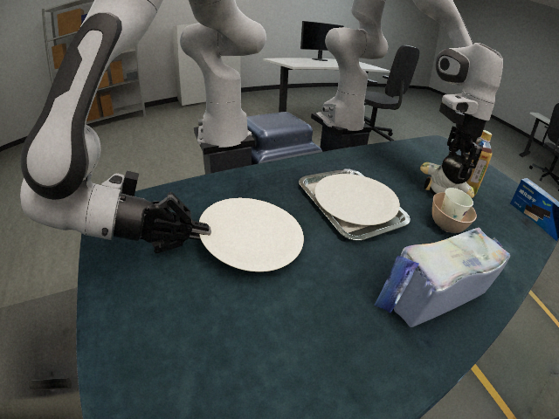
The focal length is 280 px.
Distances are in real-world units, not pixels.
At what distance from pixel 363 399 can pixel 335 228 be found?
1.122ft

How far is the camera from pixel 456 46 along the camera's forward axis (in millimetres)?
582

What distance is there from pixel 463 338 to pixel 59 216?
68.5 cm

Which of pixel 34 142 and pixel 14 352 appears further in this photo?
pixel 14 352

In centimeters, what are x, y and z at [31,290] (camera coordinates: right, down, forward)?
(-146.4, 47.6, 113.3)

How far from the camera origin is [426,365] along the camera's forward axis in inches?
13.29

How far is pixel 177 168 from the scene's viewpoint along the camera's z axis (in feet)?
7.403

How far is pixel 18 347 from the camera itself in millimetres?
846

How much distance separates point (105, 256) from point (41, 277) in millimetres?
1352

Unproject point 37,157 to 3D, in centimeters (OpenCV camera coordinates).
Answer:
(-28.8, -6.2, 24.0)

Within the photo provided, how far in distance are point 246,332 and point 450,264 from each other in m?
0.326

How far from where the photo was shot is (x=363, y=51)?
85.3 centimetres

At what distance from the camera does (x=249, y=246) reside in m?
0.512

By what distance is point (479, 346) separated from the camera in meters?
0.349

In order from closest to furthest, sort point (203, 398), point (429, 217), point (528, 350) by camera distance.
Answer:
point (203, 398), point (429, 217), point (528, 350)

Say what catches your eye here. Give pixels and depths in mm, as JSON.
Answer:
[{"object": "silver metal tray", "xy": [384, 227], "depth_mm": 593}, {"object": "white plate", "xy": [251, 239], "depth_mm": 529}, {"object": "blue cookie box", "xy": [541, 209], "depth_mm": 605}]

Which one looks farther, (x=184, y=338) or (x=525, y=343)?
(x=525, y=343)

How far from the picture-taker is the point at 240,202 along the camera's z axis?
1.973 ft
